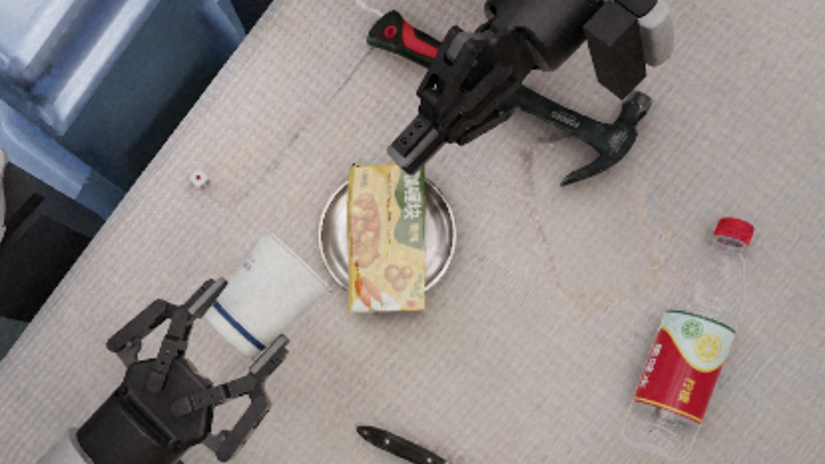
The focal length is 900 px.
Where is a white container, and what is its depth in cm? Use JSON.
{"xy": [252, 321], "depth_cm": 68.1}
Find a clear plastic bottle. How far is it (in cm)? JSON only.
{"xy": [694, 329], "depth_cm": 80.6}
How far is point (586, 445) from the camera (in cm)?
87.0
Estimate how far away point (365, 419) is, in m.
0.904
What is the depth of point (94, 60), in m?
1.032
